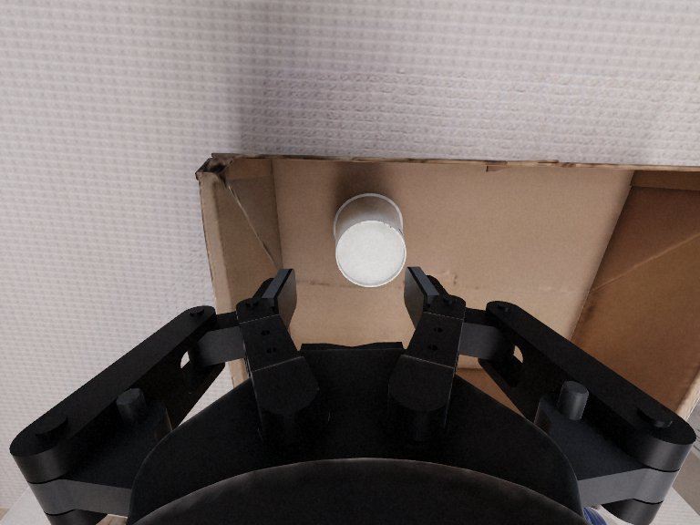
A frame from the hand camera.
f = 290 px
the white paper cup @ (365, 225) sideways distance from gripper: right by 1.1 cm
the spot at (679, 305) or the spot at (416, 259) closer to end-of-arm tool: the spot at (416, 259)
sideways and up-down TCP shift to the spot at (683, 322): right by 26.0 cm, down by 5.6 cm
wrist frame vert delta from the gripper's centerline to the white paper cup @ (365, 225): up by 1.8 cm
the white paper cup @ (365, 225) observed depth: 21.0 cm
